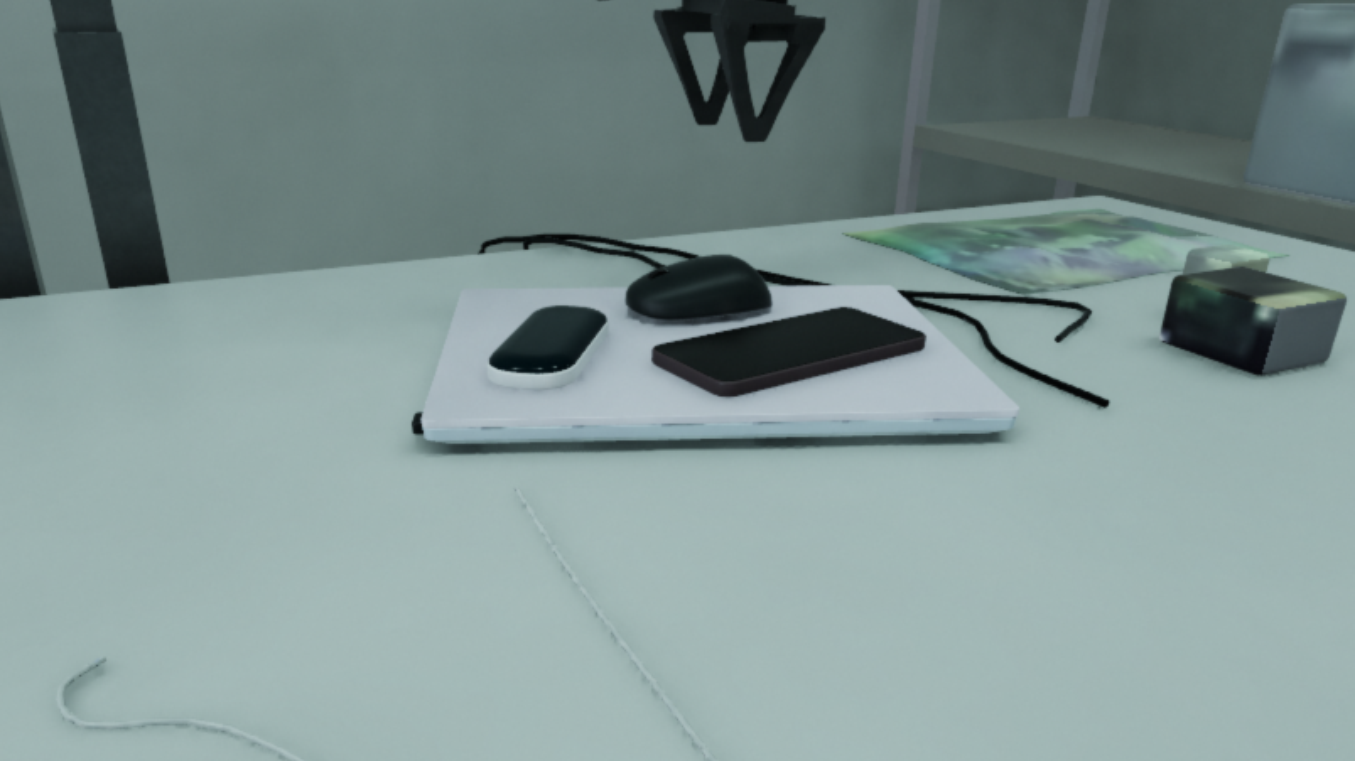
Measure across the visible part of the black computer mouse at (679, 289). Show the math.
Real span: about 9.1 cm
Edges: (626, 296), (764, 279)
Span in pixels = sqrt((764 - 626)^2 + (296 - 279)^2) = 139 px
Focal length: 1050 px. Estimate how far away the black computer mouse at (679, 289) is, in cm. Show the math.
Distance from the camera = focal length * real span / span in pixels = 1050 * 9.1 / 139 = 68.7 cm
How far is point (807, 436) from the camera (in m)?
0.553
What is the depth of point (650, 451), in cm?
54.2
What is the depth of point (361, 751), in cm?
33.1
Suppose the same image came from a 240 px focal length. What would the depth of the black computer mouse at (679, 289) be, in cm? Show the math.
Distance from the camera = focal length * real span / span in pixels = 240 * 9.1 / 139 = 15.7 cm
